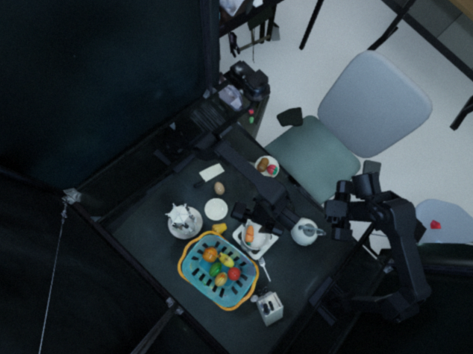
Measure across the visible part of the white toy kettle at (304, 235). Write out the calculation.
Physical size ≈ 11.7 cm
Edge pixels: (298, 243), (315, 223)
Apparent size = √((315 − 298)² + (243 − 223)²) = 26 px
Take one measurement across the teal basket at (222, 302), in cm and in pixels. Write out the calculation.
Physical size ≈ 28.6 cm
Edge pixels: (187, 244), (250, 295)
Apparent size = √((250 − 187)² + (295 − 244)²) = 81 px
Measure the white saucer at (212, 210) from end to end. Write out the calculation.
Physical size ≈ 9.7 cm
Edge pixels: (204, 209), (227, 209)
Apparent size = 227 − 204 = 23 px
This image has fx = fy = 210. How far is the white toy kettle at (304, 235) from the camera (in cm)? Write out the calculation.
Depth = focal length × physical size ÷ apparent size = 210 × 11.7 ÷ 26 = 94.5 cm
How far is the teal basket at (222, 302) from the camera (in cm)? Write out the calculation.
Depth = focal length × physical size ÷ apparent size = 210 × 28.6 ÷ 81 = 74.1 cm
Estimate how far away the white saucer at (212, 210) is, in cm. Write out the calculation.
Depth = focal length × physical size ÷ apparent size = 210 × 9.7 ÷ 23 = 88.6 cm
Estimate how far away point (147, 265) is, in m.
0.80
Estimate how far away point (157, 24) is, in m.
0.61
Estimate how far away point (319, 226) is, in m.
0.97
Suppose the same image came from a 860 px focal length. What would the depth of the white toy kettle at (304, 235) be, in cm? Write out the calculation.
Depth = focal length × physical size ÷ apparent size = 860 × 11.7 ÷ 26 = 387.0 cm
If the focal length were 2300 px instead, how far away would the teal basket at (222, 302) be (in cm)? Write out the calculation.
Depth = focal length × physical size ÷ apparent size = 2300 × 28.6 ÷ 81 = 812.1 cm
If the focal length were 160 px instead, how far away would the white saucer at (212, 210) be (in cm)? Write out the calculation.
Depth = focal length × physical size ÷ apparent size = 160 × 9.7 ÷ 23 = 67.5 cm
